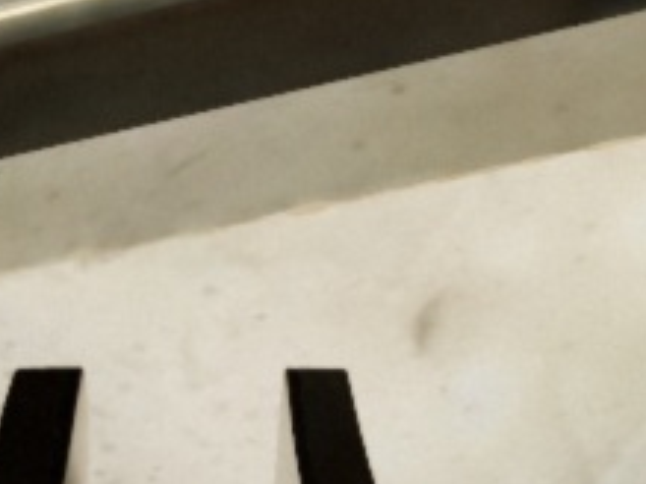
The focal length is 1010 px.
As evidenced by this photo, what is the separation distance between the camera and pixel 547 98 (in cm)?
17.0

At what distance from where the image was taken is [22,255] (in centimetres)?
16.1

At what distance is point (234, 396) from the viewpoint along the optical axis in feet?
0.601

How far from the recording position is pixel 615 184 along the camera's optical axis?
0.164 meters

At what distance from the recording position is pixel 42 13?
0.205 metres

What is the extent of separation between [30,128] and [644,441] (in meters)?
0.147

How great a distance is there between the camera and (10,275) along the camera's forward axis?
15.8cm

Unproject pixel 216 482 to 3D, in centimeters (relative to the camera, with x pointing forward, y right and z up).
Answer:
(19.8, -2.1, -4.8)

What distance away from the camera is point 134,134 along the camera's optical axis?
183mm

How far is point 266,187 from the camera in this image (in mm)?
164

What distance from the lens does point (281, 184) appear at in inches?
6.47

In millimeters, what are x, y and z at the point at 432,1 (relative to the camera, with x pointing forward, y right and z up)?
(240, 24, 55)

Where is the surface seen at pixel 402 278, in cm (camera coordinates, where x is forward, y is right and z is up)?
(17.0, 1.3, -0.6)
